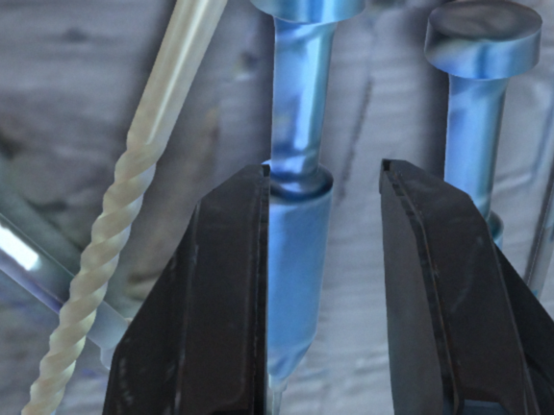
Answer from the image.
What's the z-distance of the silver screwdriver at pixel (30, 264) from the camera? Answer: about 151 mm
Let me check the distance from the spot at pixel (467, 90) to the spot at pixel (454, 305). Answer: about 57 mm
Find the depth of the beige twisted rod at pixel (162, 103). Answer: about 135 mm
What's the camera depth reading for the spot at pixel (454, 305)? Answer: about 82 mm
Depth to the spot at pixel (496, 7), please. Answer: about 131 mm
